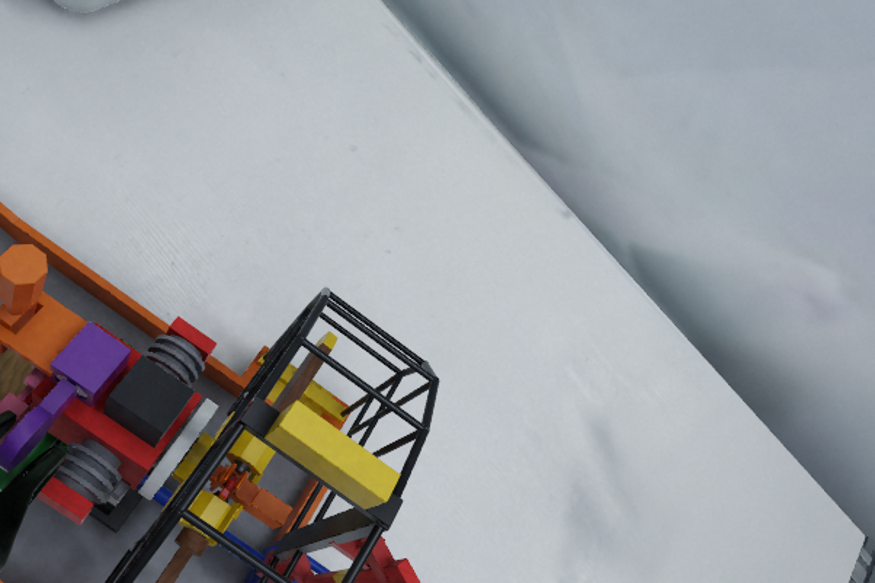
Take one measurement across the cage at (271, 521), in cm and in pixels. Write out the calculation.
Physical span ≈ 7.6 cm
Endpoints: (196, 468), (355, 580)
Apparent span = √((355 - 196)² + (580 - 468)²) = 194 px
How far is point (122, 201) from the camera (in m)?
0.593
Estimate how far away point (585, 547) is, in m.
0.628
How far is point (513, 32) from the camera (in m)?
0.817
